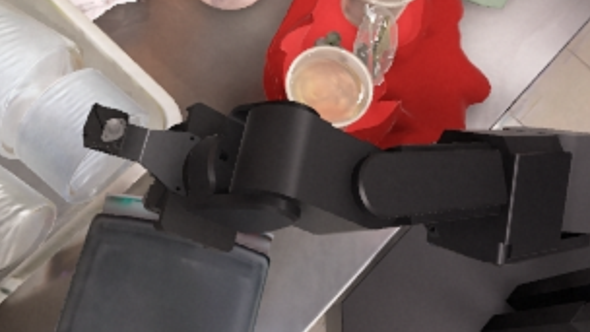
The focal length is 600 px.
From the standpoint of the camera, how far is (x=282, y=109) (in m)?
0.375

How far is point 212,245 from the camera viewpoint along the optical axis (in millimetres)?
444

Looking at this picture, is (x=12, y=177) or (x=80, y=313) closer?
(x=80, y=313)

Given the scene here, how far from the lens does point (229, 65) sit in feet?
2.456

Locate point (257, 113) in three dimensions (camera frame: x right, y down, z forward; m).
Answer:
(-0.025, -0.033, 0.382)

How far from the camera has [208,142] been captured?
40.4 cm

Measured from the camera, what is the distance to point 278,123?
0.372 m

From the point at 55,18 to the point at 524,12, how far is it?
60.0cm

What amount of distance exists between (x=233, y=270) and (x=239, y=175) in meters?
0.166

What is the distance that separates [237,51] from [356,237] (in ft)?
0.904

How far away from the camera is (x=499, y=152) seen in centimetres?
46.6

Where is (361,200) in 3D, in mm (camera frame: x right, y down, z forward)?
(42, 22, 379)

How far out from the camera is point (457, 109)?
708 millimetres

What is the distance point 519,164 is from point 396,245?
0.908 meters

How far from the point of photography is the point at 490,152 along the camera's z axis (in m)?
0.459

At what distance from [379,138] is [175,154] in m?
0.312

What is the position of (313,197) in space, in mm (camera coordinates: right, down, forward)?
(11, 19, 368)

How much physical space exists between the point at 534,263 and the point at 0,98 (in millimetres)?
1202

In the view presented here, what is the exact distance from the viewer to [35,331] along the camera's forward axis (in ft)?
2.044
